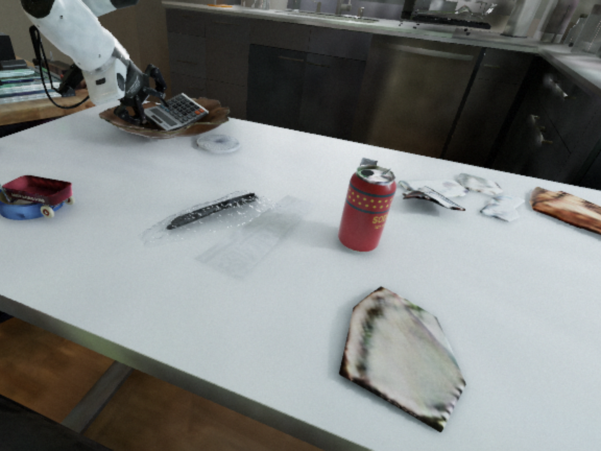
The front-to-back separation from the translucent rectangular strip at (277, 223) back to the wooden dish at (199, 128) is 24cm.
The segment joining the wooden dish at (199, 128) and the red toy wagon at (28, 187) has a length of 39cm.
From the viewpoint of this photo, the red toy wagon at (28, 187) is 54cm away.
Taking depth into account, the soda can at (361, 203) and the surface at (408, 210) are 21cm apart.
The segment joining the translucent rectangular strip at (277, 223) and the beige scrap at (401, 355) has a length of 28cm.
